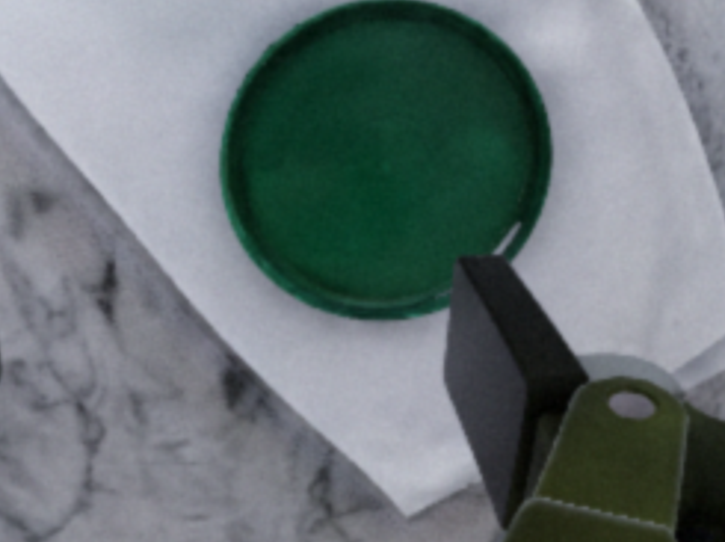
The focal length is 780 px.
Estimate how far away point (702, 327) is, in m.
0.210
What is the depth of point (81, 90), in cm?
19.9
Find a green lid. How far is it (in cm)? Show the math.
Location: (406, 116)
Opposite edges: (219, 158), (552, 158)
Span in pixels = 552 - 219 = 333 px
True span ≈ 8.9 cm
Distance from the camera = focal length * true span / span in pixels = 780 * 8.9 / 333 = 20.8 cm
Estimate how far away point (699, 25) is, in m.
0.198
